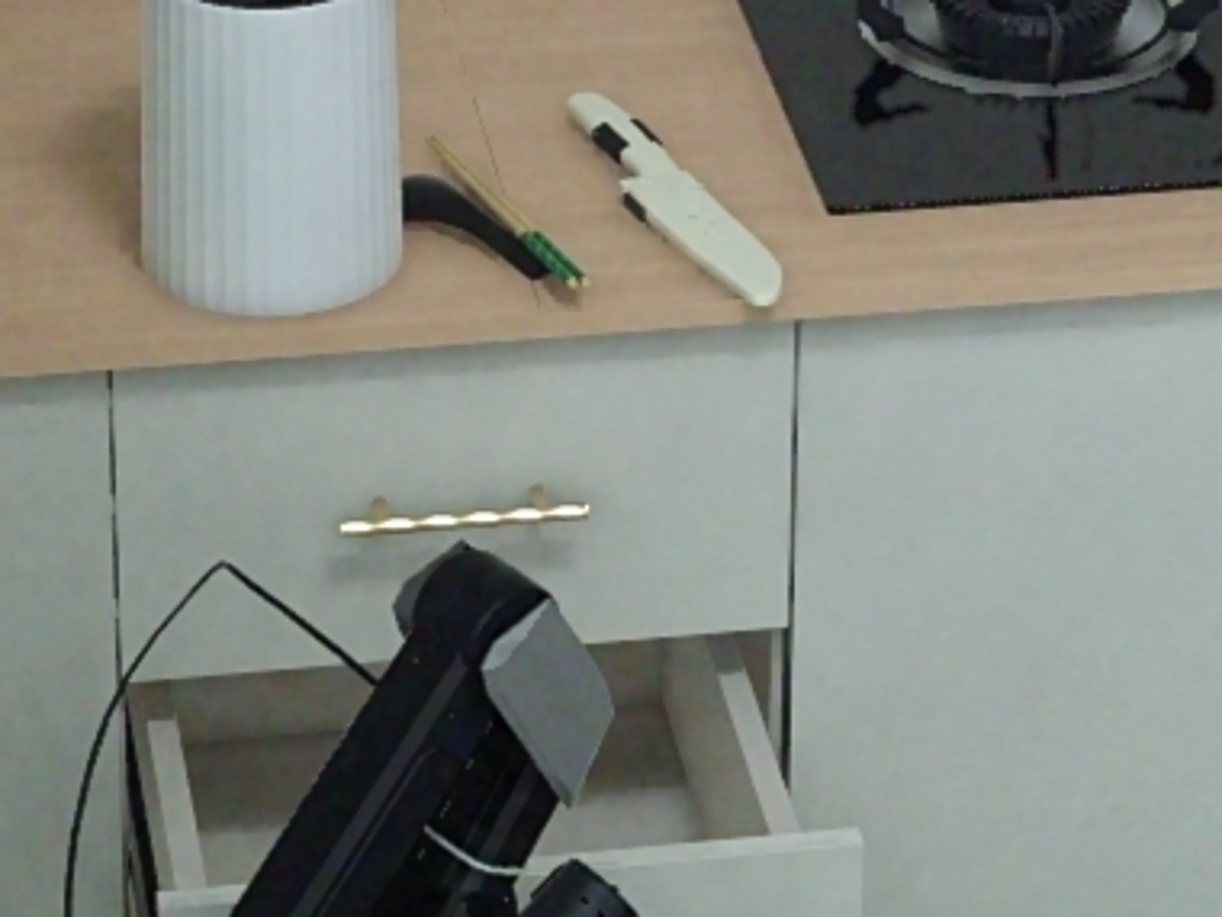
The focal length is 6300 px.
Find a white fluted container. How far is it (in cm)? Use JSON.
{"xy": [316, 220], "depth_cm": 366.1}
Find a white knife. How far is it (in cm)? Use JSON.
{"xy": [586, 107], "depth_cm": 390.4}
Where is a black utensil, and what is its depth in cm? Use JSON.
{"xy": [455, 207], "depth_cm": 376.7}
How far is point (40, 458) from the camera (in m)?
3.682
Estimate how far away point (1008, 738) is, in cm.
392.0
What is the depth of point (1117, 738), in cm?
393.9
